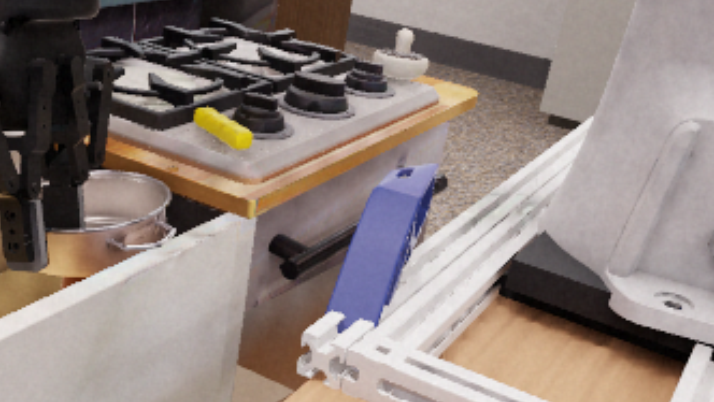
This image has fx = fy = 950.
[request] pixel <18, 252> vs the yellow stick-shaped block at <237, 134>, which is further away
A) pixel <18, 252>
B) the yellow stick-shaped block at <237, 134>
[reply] B
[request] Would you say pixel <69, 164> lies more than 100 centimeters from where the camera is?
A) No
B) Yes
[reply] A
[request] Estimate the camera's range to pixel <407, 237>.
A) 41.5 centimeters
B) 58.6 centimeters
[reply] A
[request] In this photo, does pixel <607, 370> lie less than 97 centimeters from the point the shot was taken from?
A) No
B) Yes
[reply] B
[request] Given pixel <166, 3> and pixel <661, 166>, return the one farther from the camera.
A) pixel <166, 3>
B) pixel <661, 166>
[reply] A
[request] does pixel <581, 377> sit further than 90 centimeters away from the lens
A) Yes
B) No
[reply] B
